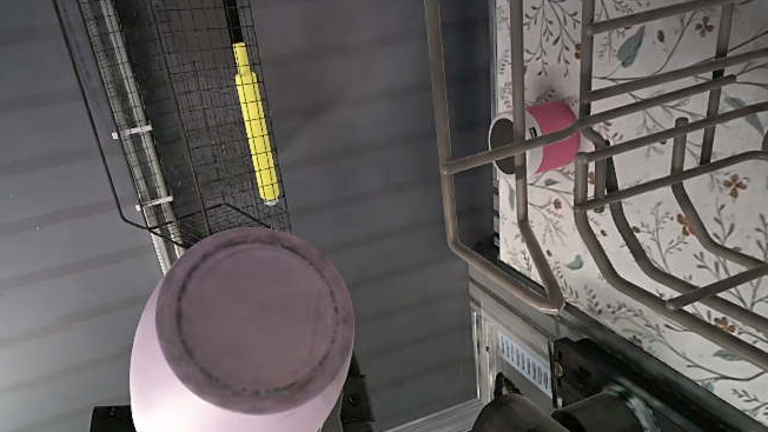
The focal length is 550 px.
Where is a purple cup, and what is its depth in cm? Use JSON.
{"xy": [258, 330], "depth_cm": 14.6}
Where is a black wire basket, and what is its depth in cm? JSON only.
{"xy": [178, 110], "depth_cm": 39.9}
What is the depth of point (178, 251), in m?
0.59
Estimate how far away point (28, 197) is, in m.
0.55
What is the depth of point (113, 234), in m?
0.59
